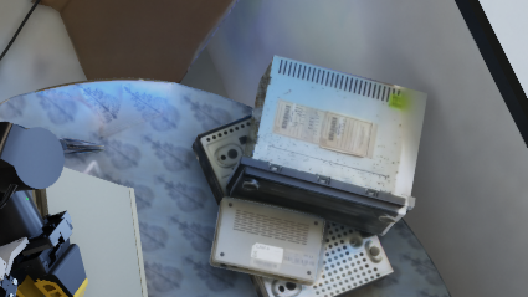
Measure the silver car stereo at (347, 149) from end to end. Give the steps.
True size ≈ 20.1 cm
Endpoints: (249, 125), (415, 167)
Size in the image = √((415 − 249)² + (167 − 125)²) = 171 px
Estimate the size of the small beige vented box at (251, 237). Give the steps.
True size ≈ 12.8 cm
Endpoints: (215, 230), (320, 252)
Size in the image = √((320 − 215)² + (252 − 230)²) = 107 px
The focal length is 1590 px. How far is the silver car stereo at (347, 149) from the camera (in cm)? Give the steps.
Distance from the camera = focal length × true size / size in the image = 1590 × 20.1 / 171 = 186.9 cm
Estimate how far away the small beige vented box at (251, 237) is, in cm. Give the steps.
Distance from the camera = focal length × true size / size in the image = 1590 × 12.8 / 107 = 190.2 cm
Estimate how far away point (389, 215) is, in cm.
185.4
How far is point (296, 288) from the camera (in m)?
1.901
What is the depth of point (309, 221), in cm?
190.6
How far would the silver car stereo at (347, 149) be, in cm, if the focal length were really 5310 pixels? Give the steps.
Distance from the camera = focal length × true size / size in the image = 5310 × 20.1 / 171 = 624.2 cm
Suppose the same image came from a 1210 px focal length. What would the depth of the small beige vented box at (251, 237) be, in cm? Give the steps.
Distance from the camera = focal length × true size / size in the image = 1210 × 12.8 / 107 = 144.7 cm
